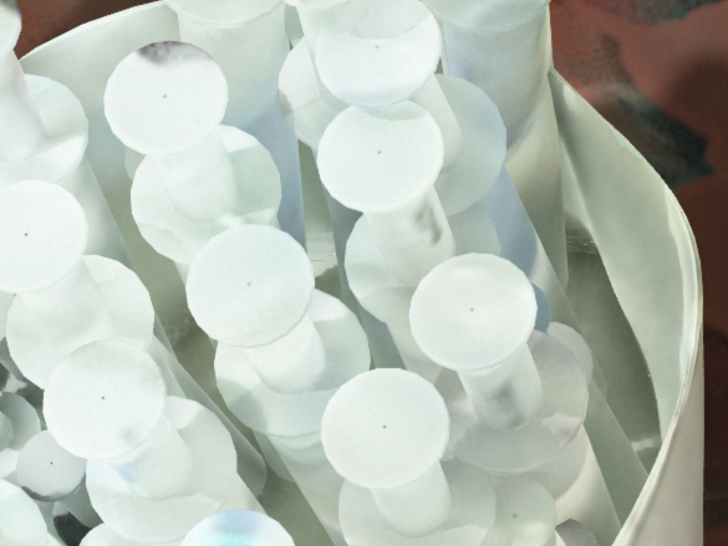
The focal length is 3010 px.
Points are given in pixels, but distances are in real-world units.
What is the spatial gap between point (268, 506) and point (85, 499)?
0.354ft

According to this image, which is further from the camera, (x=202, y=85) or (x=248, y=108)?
(x=248, y=108)

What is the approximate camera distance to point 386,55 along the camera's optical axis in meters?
0.455

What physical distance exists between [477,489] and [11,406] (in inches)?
4.25

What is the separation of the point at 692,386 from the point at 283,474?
0.139m

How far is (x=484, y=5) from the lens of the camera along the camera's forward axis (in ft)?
1.627

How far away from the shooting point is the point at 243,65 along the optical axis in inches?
21.17

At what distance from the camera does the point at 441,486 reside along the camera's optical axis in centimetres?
47.0

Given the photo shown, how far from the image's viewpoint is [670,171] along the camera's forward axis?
640mm

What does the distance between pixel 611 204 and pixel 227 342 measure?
12.4 cm

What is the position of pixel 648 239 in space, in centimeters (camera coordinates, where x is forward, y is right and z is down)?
(53.5, 5.0, -0.6)

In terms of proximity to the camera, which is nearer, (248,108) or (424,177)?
(424,177)

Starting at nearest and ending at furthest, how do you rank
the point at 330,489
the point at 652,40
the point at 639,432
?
the point at 330,489 → the point at 639,432 → the point at 652,40

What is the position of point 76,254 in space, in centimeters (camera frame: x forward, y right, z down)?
(47.1, -4.5, -0.3)

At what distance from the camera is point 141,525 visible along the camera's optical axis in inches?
19.25

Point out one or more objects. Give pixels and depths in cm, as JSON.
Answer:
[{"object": "standing syringe", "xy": [393, 471], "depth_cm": 44.8}, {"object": "syringes", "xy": [96, 379], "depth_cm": 46.2}]

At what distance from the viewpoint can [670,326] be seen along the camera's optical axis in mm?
541

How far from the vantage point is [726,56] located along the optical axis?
647mm
